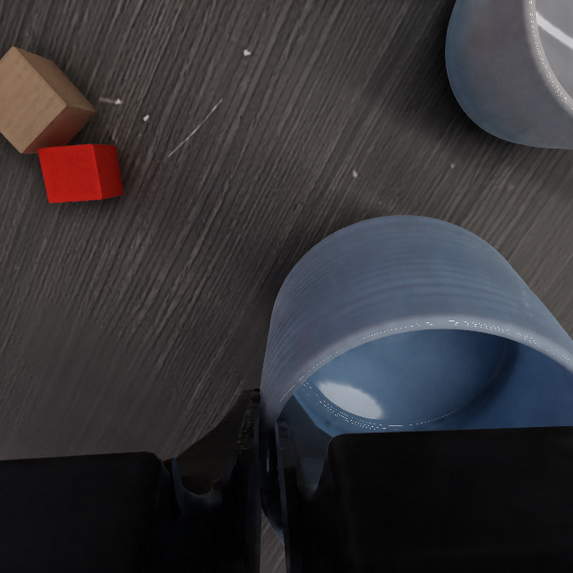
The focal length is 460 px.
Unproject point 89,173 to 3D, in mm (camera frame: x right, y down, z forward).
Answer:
(-85, -49, 198)

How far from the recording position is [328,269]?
142mm

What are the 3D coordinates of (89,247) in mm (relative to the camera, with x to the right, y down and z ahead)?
(-101, -20, 234)

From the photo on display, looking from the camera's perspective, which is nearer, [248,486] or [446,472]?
[446,472]

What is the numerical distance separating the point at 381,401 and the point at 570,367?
107mm

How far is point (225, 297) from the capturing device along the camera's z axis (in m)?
0.24

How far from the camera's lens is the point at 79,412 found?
0.26 meters

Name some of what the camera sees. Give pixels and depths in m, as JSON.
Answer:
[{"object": "red block", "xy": [96, 178], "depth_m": 0.199}]

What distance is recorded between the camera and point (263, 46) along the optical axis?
0.672ft

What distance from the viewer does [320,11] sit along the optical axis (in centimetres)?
20.0

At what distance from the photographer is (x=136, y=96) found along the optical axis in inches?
8.37

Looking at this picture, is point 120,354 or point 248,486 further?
point 120,354

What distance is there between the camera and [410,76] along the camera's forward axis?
206mm

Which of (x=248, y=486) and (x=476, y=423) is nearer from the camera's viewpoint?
(x=248, y=486)

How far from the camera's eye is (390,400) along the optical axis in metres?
0.20

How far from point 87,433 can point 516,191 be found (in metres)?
0.26

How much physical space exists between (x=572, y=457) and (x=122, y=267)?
22.9cm

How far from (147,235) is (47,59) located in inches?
3.46
